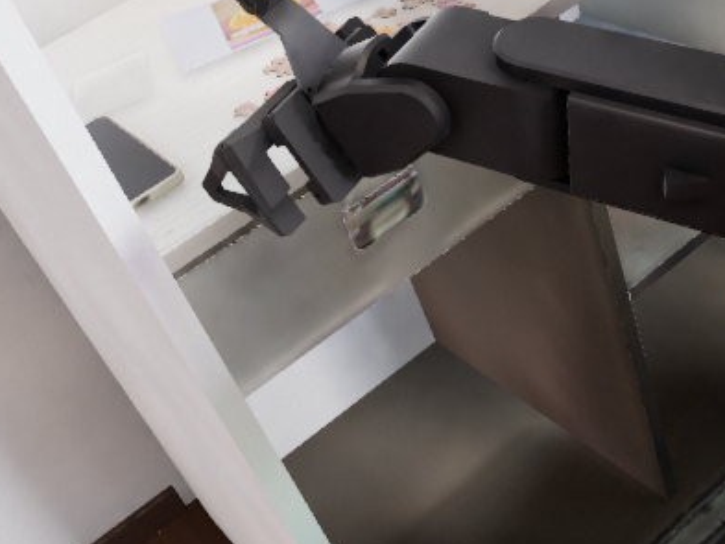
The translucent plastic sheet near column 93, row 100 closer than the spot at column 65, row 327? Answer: Yes.
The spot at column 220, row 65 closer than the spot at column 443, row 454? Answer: Yes.
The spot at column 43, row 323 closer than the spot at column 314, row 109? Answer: No.
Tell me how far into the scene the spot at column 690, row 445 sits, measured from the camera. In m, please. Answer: 1.42 m.
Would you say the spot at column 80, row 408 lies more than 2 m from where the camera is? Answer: No.
